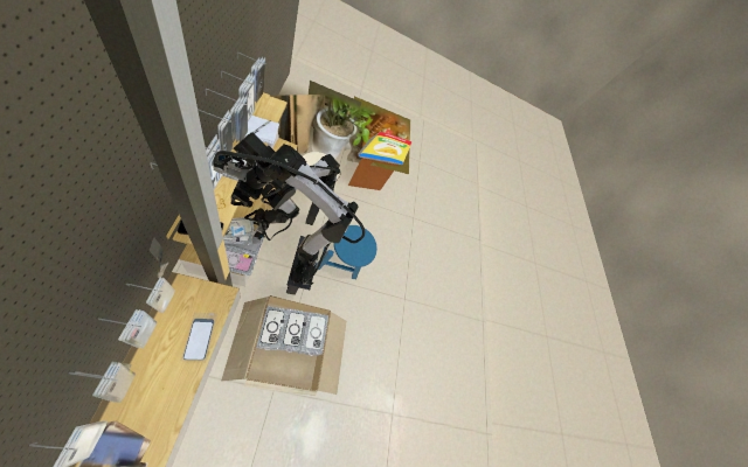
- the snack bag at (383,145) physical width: 0.29 meters
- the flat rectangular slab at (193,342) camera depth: 1.14 meters
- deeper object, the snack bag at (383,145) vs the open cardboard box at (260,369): the snack bag
